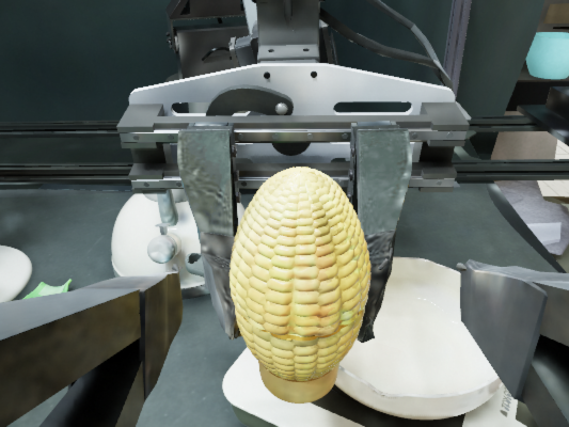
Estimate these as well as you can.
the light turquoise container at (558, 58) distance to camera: 0.968 metres
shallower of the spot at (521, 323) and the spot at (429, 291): the spot at (521, 323)
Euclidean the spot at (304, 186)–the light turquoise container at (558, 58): 1.060 metres
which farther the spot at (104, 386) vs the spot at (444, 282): the spot at (444, 282)
